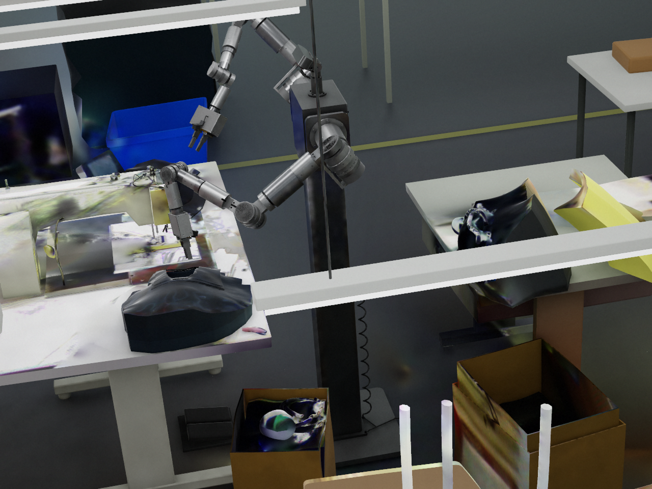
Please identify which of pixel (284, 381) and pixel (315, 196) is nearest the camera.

Pixel (315, 196).

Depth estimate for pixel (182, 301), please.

About 4.15 m.

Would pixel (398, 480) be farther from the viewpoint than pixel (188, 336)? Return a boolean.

False

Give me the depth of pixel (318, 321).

About 4.95 m.

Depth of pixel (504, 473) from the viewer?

About 4.55 m.

